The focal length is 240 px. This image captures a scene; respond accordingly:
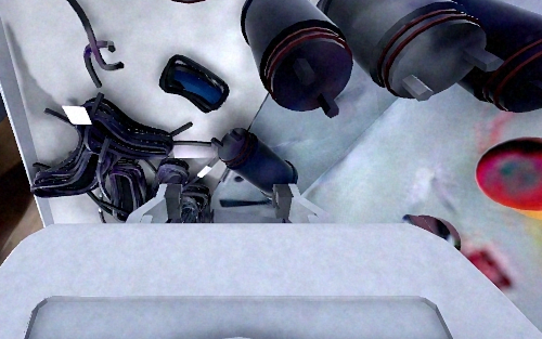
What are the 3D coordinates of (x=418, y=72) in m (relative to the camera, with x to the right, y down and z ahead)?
(0.060, -0.043, 0.117)

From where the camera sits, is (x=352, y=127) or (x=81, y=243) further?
(x=352, y=127)

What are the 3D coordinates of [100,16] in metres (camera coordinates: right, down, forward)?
(-0.115, -0.103, 0.135)

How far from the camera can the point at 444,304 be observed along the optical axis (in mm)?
109

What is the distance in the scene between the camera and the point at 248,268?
10.5 cm

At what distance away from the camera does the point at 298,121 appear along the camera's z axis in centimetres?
24.5

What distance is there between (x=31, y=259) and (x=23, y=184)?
1.923 feet

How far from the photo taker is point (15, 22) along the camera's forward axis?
0.123 m

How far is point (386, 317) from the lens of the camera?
10.3cm

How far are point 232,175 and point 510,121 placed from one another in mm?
222

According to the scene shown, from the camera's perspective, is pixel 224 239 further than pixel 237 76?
No

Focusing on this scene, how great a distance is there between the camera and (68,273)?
8.7 centimetres

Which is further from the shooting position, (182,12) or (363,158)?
(363,158)

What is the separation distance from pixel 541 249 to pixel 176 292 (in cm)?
18.4

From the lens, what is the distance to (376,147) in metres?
0.256

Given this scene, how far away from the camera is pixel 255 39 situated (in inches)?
4.87

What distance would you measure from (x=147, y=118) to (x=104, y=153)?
0.050 metres
